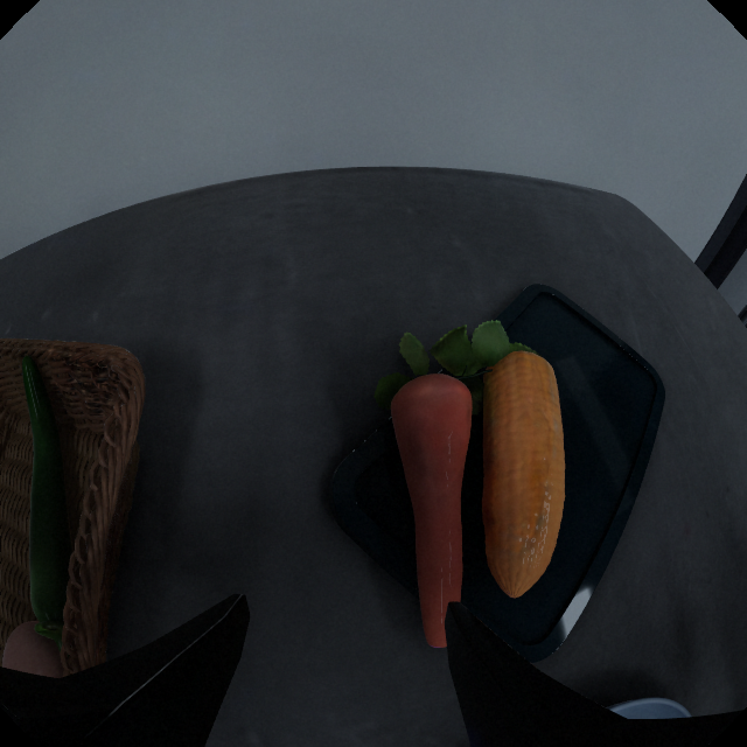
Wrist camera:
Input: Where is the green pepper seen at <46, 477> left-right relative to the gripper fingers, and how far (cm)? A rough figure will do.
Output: left 17 centimeters
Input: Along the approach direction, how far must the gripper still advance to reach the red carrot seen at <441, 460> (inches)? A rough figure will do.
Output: 3 inches
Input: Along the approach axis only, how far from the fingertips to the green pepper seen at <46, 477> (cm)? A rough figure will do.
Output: 4 centimeters
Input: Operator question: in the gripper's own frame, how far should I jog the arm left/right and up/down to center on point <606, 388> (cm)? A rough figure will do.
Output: right 19 centimeters and up 4 centimeters
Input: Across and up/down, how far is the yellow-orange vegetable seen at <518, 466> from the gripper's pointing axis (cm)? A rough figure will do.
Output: right 7 centimeters and up 2 centimeters
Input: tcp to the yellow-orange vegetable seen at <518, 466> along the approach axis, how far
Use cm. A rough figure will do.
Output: 7 centimeters
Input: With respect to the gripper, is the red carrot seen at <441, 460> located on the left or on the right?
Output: right
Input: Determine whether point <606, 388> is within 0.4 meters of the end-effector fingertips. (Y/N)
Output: Y
